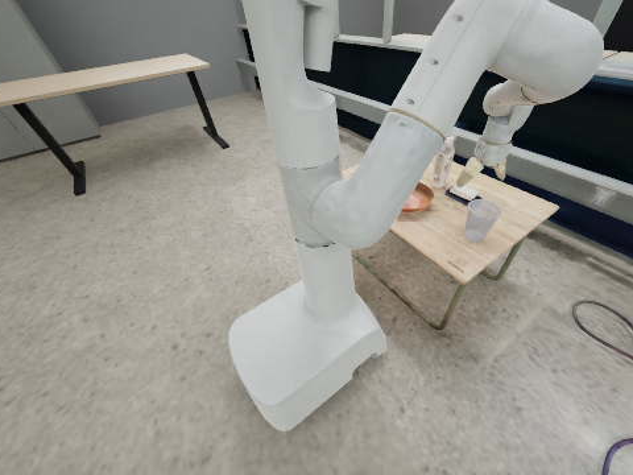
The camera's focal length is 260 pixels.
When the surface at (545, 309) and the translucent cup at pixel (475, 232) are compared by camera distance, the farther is the surface at (545, 309).
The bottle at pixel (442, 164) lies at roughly 106cm from the camera.
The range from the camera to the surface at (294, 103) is 45cm.
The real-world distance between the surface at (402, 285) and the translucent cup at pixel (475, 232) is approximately 55cm.
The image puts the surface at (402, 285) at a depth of 132cm.
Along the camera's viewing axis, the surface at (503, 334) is 107cm out.
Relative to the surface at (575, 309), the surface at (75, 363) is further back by 18cm.
